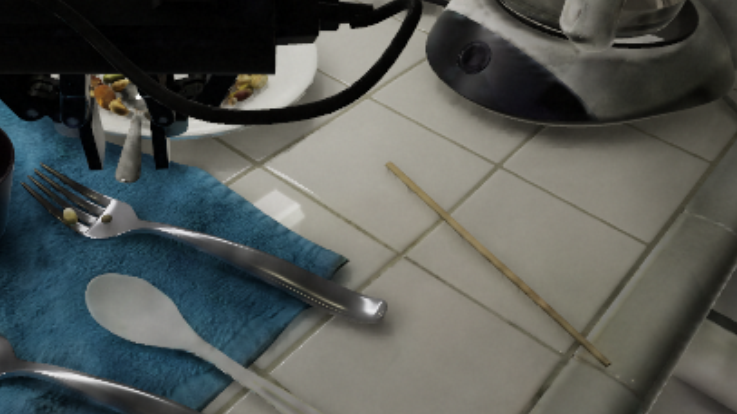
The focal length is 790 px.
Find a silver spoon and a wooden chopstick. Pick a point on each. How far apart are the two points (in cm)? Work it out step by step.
Silver spoon: at (127, 170), depth: about 43.3 cm
Wooden chopstick: at (547, 310), depth: about 41.5 cm
Difference in the image plane: about 23.8 cm
Depth difference = 43.3 - 41.5 = 1.8 cm
Distance = sqrt(difference in the image plane^2 + depth difference^2) = sqrt(23.8^2 + 1.8^2) = 23.9 cm
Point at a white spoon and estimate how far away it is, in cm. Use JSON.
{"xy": [136, 322], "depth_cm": 38.5}
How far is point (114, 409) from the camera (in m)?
0.34
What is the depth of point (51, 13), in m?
0.24
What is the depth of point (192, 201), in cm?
45.0
